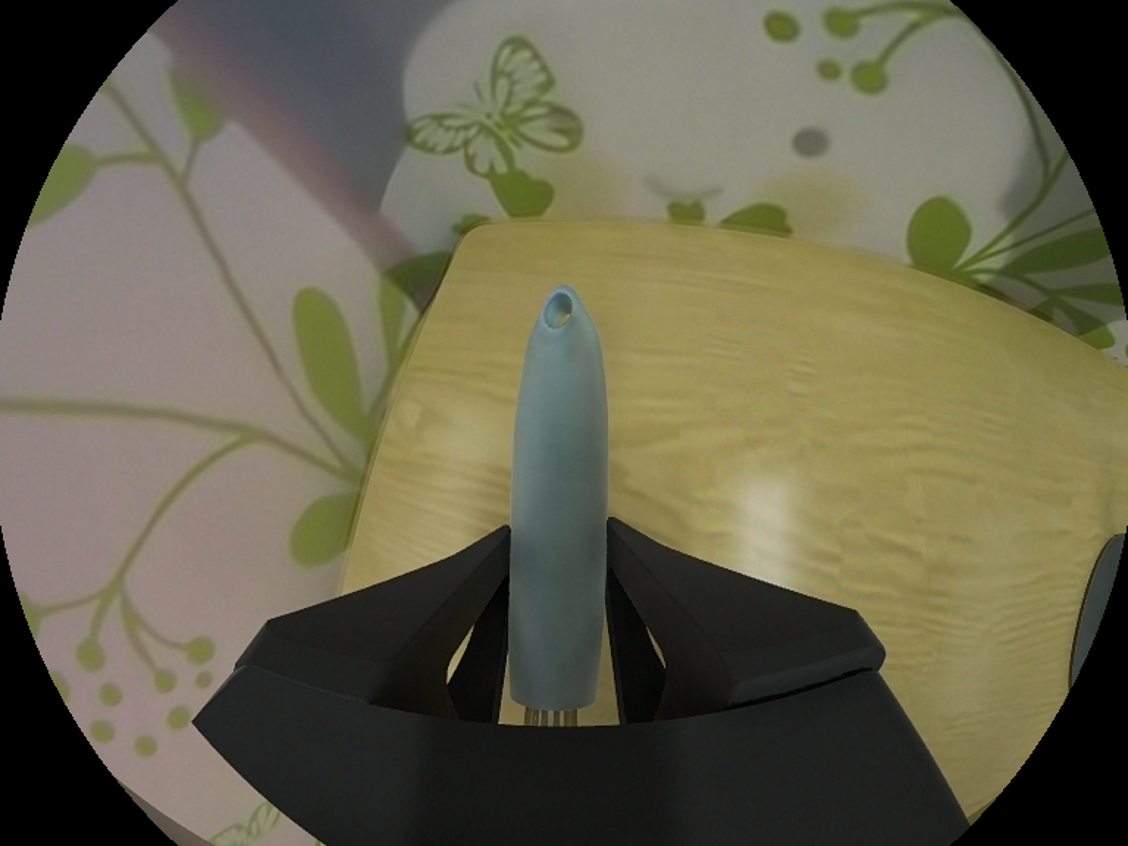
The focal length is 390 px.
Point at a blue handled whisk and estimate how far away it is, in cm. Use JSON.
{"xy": [558, 646], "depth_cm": 7.9}
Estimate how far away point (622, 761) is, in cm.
2.3
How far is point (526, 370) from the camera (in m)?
0.114
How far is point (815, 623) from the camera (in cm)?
3.1
